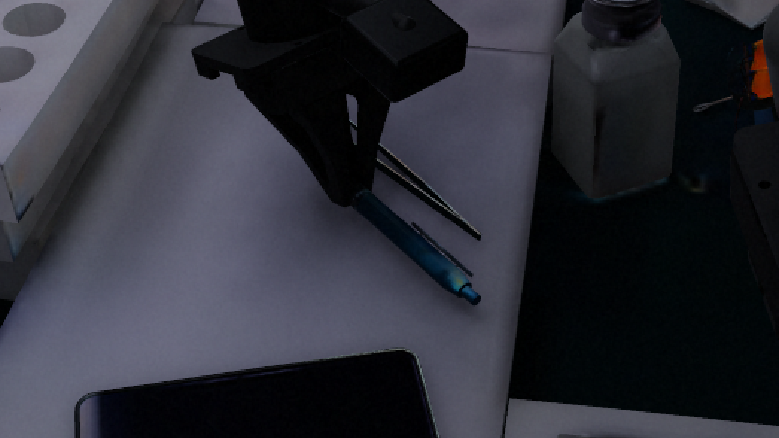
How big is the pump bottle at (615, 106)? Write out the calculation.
Actual size ~ 7.3 cm
Opposite edges: (552, 103), (676, 109)
Apparent size = sqrt((676 - 552)**2 + (109 - 103)**2) = 124 px
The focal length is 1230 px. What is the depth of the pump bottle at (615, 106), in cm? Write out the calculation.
Distance from the camera = focal length * actual size / apparent size = 1230 * 7.3 / 124 = 72.4 cm
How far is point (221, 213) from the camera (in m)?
0.675
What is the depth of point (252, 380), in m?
0.578
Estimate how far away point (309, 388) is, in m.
0.573
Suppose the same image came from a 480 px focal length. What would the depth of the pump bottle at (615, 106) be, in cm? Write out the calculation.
Distance from the camera = focal length * actual size / apparent size = 480 * 7.3 / 124 = 28.3 cm
